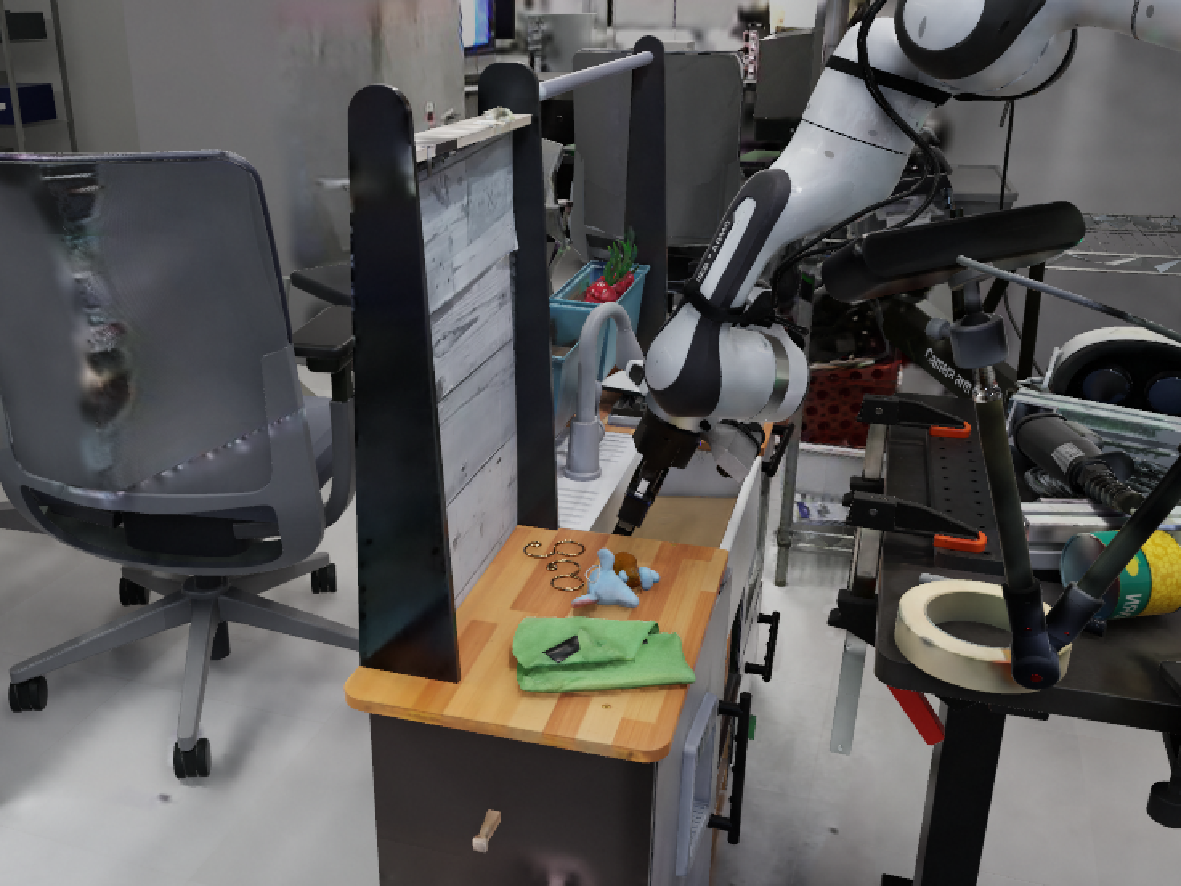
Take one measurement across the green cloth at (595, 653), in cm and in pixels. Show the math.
Real span ≈ 15.6 cm
Edge pixels: (516, 656), (681, 651)
Span in the image = √((681 − 516)² + (656 − 651)²) = 165 px
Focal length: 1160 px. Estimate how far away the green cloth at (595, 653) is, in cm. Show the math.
Distance from the camera = focal length × real span / span in the image = 1160 × 15.6 / 165 = 109.7 cm
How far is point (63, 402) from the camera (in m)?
1.741
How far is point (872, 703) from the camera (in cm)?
202.9
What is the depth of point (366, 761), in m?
1.896
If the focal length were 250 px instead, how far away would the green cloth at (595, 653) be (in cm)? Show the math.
Distance from the camera = focal length × real span / span in the image = 250 × 15.6 / 165 = 23.6 cm
